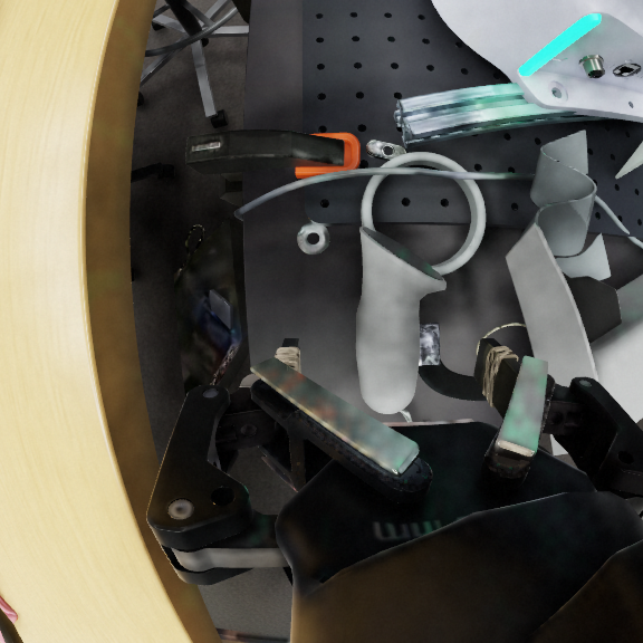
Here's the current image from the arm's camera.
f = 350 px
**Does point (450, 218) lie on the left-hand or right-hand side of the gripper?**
To center on point (450, 218), the arm must translate right.

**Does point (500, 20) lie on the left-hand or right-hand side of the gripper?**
To center on point (500, 20), the arm must translate right.

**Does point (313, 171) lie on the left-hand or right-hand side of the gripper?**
To center on point (313, 171), the arm must translate left.

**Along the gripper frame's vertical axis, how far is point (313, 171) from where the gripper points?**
The up/down offset of point (313, 171) from the tool axis, in gripper coordinates, is 8.7 cm up.

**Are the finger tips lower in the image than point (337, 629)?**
No.

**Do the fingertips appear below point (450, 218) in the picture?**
Yes.

